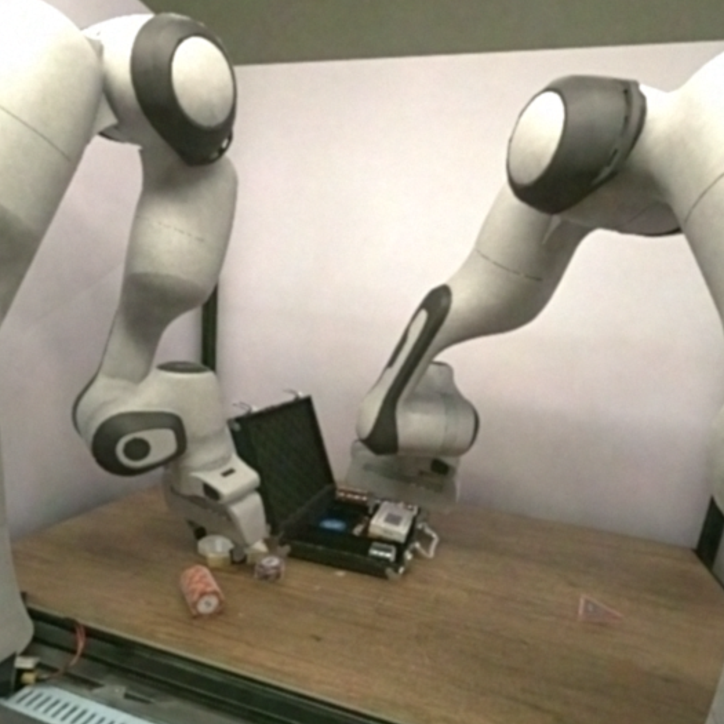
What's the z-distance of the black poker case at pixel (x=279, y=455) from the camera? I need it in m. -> 0.874 m.
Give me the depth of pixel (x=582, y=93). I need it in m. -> 0.424 m.
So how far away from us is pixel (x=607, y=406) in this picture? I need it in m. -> 1.073 m.
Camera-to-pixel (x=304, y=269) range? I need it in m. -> 1.256 m.
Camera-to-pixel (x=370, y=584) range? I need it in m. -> 0.714 m.
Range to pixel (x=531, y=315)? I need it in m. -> 0.609 m.
